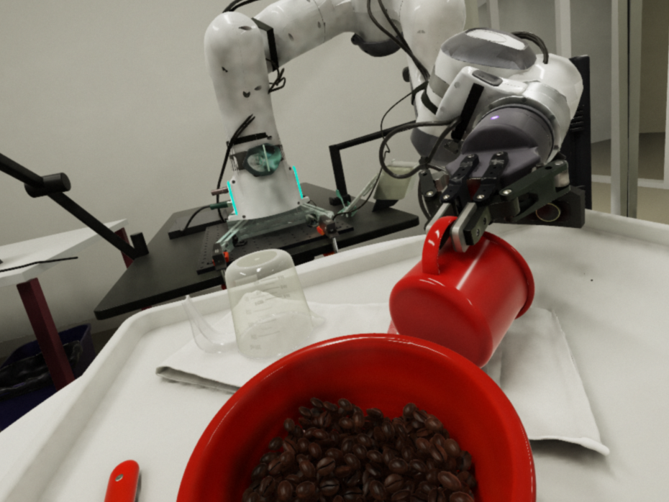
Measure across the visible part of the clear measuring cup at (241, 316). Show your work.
Real span ≈ 11.7 cm
Opposite edges: (195, 343), (300, 284)
Span in the image = √((300 − 195)² + (343 − 284)²) = 120 px
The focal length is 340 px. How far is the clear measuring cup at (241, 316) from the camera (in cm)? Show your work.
Distance = focal length × real span ÷ span in the image = 340 × 11.7 ÷ 120 = 33.1 cm
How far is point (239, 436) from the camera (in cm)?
19.8
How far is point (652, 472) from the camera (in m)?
0.176
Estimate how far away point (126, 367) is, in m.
0.367
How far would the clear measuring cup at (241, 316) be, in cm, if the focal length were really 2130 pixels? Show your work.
Distance = focal length × real span ÷ span in the image = 2130 × 11.7 ÷ 120 = 207.7 cm
